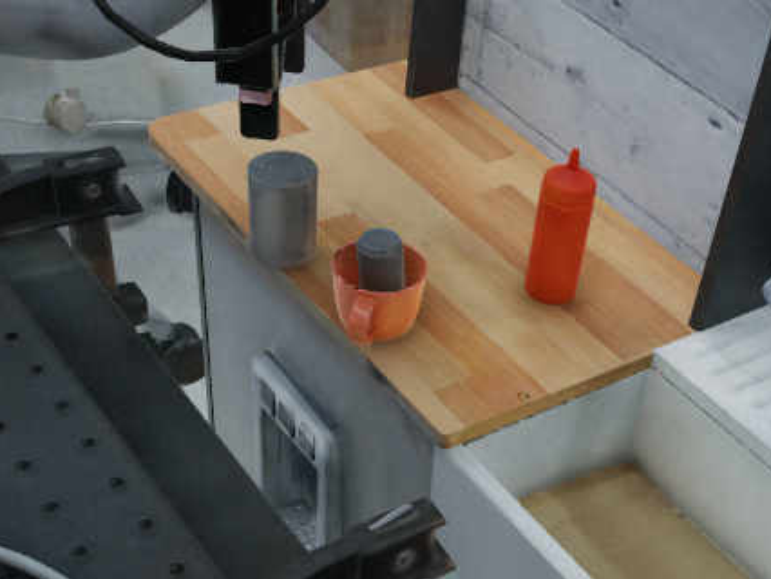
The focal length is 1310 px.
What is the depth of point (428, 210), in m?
0.919
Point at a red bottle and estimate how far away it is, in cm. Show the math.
Location: (554, 261)
Opposite edges: (534, 220), (587, 231)
Span in the image = √((587 − 534)² + (231 − 220)²) = 54 px
Physical span ≈ 3.4 cm
Distance = focal length × physical span ÷ span in the image = 1310 × 3.4 ÷ 54 = 82.5 cm
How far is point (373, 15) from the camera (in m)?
2.136
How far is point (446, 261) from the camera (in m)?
0.876
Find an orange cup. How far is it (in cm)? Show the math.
Location: (404, 304)
Opposite edges: (335, 293), (421, 293)
Span in the image = 421 − 335 = 86 px
Physical span ≈ 5.2 cm
Distance = focal length × physical span ÷ span in the image = 1310 × 5.2 ÷ 86 = 79.2 cm
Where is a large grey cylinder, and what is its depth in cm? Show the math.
Location: (283, 207)
Opposite edges: (283, 150), (283, 267)
Span in the image = 267 − 150 = 117 px
Physical span ≈ 7.4 cm
Distance = focal length × physical span ÷ span in the image = 1310 × 7.4 ÷ 117 = 82.9 cm
